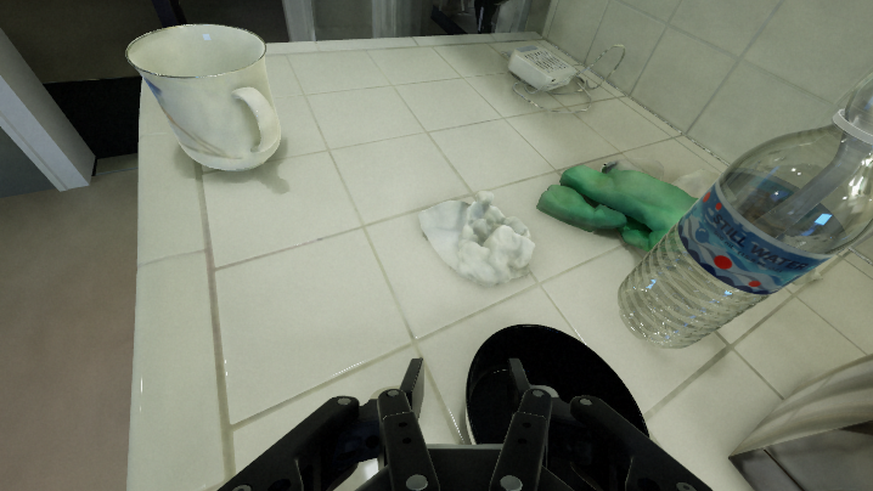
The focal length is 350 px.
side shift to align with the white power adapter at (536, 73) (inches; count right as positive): 4.0
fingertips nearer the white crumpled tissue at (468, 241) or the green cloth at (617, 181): white crumpled tissue
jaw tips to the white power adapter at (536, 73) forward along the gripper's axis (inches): 12.2
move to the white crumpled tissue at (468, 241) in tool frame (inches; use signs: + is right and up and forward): [0.1, 2.6, 3.9]
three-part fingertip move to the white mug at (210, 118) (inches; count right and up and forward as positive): [-7.7, 6.3, 2.8]
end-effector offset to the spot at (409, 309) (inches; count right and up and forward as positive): [-1.6, 0.7, 2.5]
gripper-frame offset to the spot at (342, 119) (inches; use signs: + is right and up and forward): [-5.6, 7.7, 8.0]
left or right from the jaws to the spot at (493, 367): right
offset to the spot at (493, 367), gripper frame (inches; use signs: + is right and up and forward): [0.7, -0.5, 1.4]
